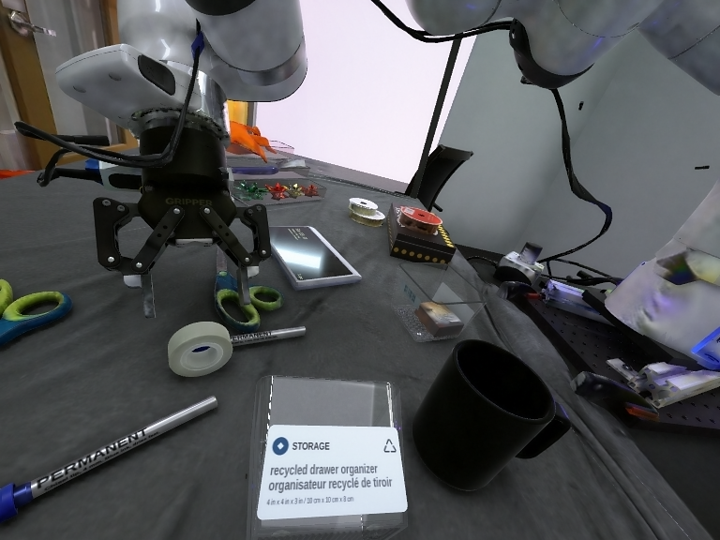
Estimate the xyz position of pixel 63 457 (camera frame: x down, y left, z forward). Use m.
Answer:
(0.132, 0.208, 0.202)

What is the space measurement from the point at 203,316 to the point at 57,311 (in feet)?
0.425

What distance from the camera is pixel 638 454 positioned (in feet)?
1.058

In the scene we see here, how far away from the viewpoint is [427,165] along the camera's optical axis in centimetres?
116.8

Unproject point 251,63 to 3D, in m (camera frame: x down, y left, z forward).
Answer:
(-0.197, 0.103, 0.276)

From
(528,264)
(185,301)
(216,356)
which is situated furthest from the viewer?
(528,264)

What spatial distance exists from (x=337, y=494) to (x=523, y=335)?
412 millimetres

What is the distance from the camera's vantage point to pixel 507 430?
0.203 metres

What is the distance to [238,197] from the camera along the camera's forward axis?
676mm

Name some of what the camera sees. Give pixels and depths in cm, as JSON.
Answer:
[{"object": "clear box", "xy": [342, 462], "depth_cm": 16.3}, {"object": "black mug", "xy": [469, 397], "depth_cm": 21.2}, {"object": "tape roll", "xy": [214, 357], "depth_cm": 28.0}]

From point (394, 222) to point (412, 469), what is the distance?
51.9cm

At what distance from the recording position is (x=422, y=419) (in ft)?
0.853

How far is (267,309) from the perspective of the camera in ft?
1.241

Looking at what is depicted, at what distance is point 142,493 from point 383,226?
684mm

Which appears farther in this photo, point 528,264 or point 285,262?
point 528,264

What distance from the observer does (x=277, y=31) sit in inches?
10.04

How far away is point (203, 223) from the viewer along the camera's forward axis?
281 mm

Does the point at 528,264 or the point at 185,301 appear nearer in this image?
the point at 185,301
